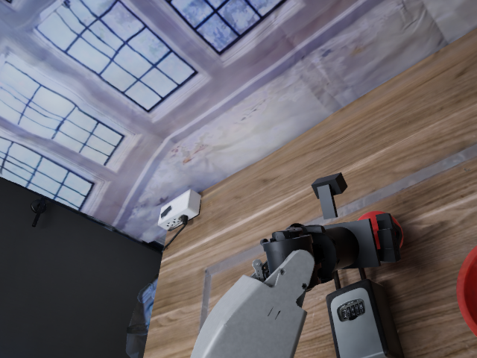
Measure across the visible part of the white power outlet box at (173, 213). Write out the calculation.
Actual size ≈ 15.4 cm
Edge pixels: (158, 223), (201, 198)
Apparent size = √((201 − 158)² + (223 − 198)²) = 50 px
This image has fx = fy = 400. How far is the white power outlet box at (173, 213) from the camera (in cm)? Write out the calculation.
Depth = focal length × actual size / apparent size = 400 × 15.4 / 50 = 123.2 cm
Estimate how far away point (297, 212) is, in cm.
86.0
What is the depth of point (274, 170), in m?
0.99
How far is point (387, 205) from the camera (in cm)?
70.6
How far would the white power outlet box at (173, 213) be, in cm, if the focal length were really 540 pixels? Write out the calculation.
Depth = focal length × actual size / apparent size = 540 × 15.4 / 50 = 166.3 cm
